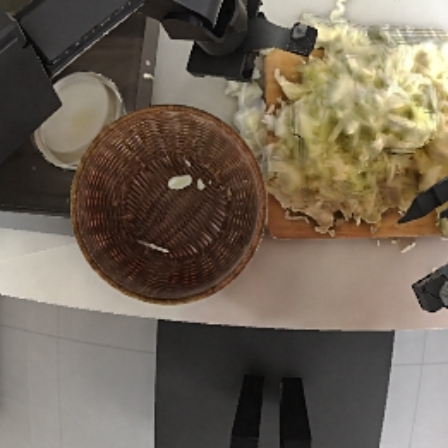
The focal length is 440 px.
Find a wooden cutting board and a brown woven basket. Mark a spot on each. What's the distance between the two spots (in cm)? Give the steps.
Wooden cutting board: at (277, 220), depth ≈ 52.2 cm
Brown woven basket: at (117, 208), depth ≈ 54.8 cm
Gap in the image plane ≈ 20.1 cm
Depth gap = 54.8 - 52.2 = 2.6 cm
Distance = √(gap in the image plane² + depth gap²) = √(20.1² + 2.6²) = 20.3 cm
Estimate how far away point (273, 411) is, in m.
1.000
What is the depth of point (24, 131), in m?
0.309
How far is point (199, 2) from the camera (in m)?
0.368
